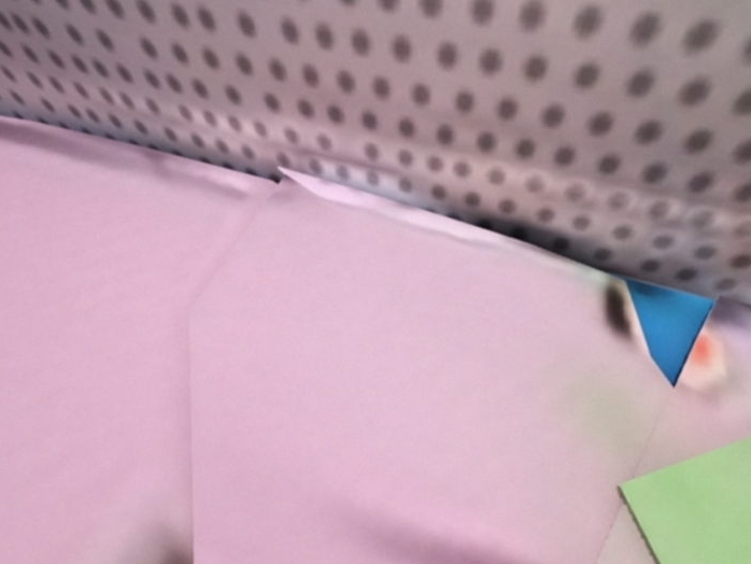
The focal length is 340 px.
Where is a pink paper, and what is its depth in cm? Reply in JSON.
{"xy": [391, 484], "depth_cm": 6.8}
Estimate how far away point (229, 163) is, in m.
0.13
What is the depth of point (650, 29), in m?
0.07
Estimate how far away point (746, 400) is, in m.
0.08
